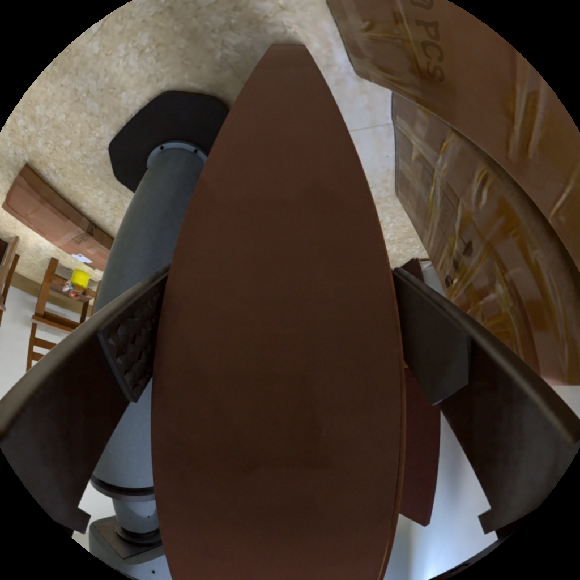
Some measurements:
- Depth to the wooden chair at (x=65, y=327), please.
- 1005 mm.
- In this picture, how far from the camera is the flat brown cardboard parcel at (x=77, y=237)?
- 724 mm.
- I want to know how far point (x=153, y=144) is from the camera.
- 454 mm.
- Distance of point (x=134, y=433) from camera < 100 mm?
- No.
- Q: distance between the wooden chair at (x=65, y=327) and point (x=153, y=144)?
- 1443 mm.
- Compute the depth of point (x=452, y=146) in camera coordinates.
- 273 mm.
